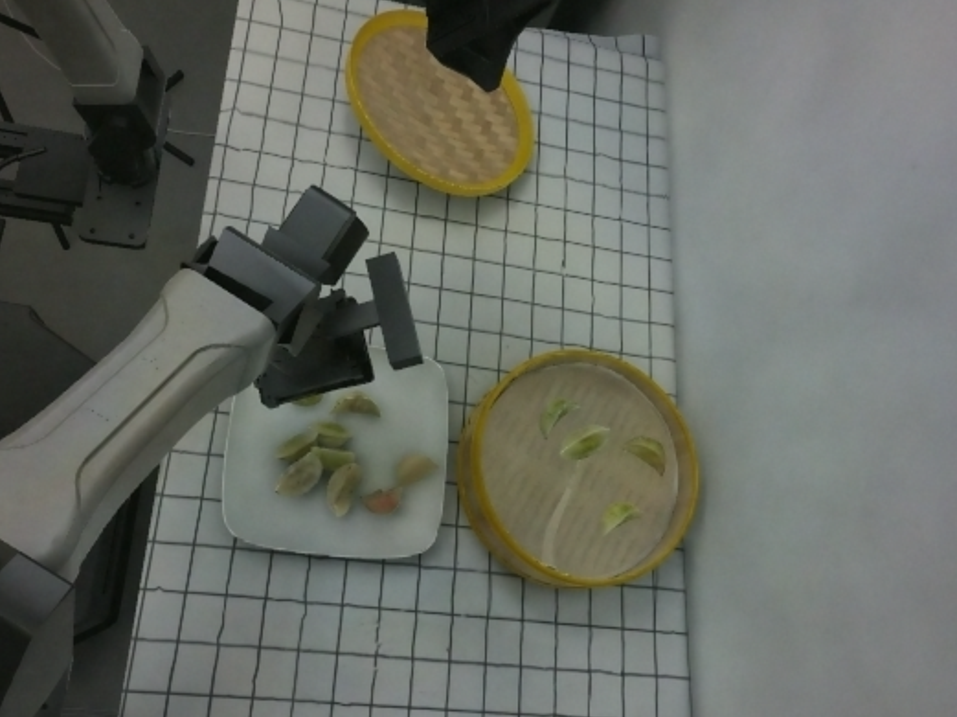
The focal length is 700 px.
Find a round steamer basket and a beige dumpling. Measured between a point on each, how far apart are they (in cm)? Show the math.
Round steamer basket: at (472, 500), depth ≈ 74.6 cm
Beige dumpling: at (344, 484), depth ≈ 73.1 cm
Difference in the image plane ≈ 13.7 cm
Depth difference = 74.6 - 73.1 = 1.5 cm
Distance = sqrt(difference in the image plane^2 + depth difference^2) = sqrt(13.7^2 + 1.5^2) = 13.8 cm
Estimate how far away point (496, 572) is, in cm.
76.8
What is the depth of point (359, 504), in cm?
75.4
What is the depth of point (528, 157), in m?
0.898
